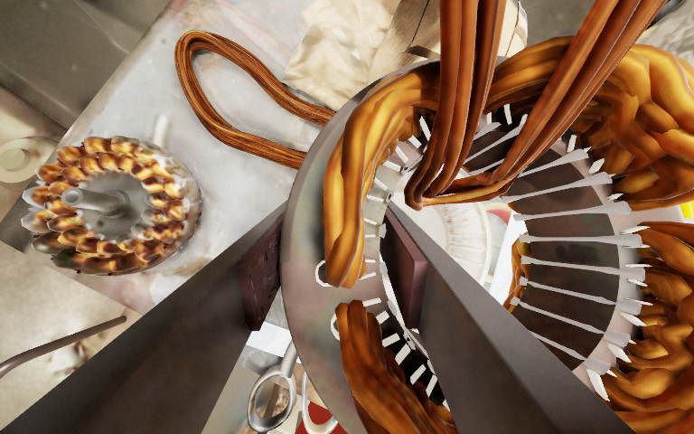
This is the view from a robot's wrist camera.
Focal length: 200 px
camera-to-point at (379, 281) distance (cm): 5.7
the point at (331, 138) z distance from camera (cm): 6.0
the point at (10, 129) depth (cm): 101.6
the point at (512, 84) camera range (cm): 5.4
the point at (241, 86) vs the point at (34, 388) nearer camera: point at (241, 86)
